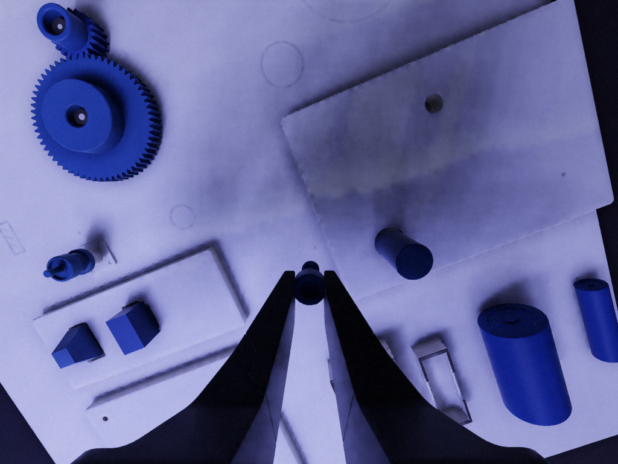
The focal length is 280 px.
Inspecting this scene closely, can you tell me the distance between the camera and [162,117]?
0.15m

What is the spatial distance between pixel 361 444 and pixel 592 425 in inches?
9.28

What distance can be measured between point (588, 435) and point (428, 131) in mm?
236

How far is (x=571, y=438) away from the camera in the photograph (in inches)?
7.60

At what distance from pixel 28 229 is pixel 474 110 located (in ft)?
0.84

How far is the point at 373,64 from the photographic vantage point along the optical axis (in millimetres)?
150

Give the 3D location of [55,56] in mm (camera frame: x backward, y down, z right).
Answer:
(-148, -92, -134)

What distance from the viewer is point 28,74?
0.15 meters

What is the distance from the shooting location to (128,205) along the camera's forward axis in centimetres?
16.3

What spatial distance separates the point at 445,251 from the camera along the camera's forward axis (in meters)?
0.15

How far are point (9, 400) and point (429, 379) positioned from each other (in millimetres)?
283

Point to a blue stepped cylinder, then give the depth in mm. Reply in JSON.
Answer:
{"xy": [62, 267], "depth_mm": 142}

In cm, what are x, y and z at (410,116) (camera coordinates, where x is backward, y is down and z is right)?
(-14.2, -5.8, 5.1)

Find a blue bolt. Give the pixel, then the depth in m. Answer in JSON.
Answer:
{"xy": [303, 280], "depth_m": 0.107}

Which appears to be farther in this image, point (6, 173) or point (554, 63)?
point (6, 173)

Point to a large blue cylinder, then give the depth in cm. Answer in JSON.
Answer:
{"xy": [516, 343], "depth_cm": 14.6}

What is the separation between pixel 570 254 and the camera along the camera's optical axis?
169 mm

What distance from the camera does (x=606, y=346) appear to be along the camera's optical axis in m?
0.17

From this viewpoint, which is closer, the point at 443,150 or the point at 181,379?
the point at 443,150

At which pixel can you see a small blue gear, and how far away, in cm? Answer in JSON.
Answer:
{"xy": [82, 41], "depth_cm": 13.6}

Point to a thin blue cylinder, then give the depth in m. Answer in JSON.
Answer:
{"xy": [602, 306], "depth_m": 0.160}

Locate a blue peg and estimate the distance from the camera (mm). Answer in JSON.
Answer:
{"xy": [394, 245], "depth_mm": 127}

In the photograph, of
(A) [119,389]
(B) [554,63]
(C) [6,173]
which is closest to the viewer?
(B) [554,63]
